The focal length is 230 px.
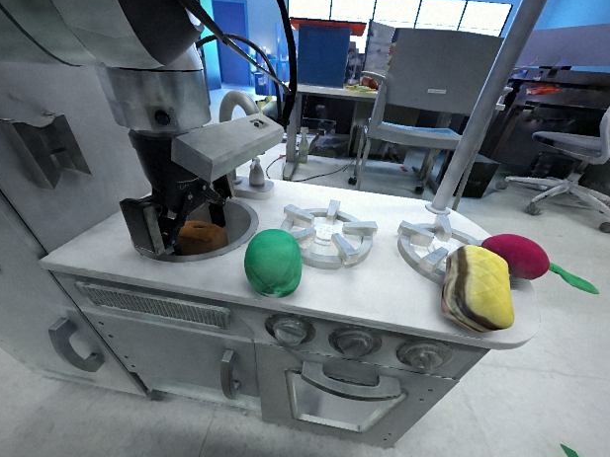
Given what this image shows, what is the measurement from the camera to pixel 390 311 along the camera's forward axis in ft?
0.771

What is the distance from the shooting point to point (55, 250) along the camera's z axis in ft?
0.899

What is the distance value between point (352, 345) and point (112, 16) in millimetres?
302

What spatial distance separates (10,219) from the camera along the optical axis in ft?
0.769

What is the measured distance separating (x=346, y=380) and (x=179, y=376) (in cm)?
28.7

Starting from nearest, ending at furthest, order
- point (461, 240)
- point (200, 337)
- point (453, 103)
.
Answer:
point (200, 337), point (461, 240), point (453, 103)

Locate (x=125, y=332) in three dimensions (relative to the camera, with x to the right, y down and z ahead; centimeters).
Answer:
(-25.5, 14.8, 33.2)

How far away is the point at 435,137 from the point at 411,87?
0.232 meters

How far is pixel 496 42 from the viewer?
2.589 feet

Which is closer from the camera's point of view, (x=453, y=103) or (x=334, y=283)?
(x=334, y=283)

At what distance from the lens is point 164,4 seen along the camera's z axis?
115mm

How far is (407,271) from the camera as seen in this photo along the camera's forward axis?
0.285 m

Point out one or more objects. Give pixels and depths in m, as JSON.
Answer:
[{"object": "yellow plush toy", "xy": [489, 292], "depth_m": 0.199}, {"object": "stove knob", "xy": [296, 331], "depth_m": 0.252}, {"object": "toy oven door", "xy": [341, 410], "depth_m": 0.389}, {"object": "cabinet door", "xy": [227, 368], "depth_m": 0.301}, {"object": "green plush toy", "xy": [280, 267], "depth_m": 0.216}, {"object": "light grey chair", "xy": [595, 149], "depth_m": 1.188}]

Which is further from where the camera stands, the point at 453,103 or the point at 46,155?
the point at 453,103

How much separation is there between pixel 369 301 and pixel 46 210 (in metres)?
0.369

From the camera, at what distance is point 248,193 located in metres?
0.405

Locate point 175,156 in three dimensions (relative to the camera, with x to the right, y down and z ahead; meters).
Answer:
(-0.105, -0.059, 0.190)

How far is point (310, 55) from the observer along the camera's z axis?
125.3cm
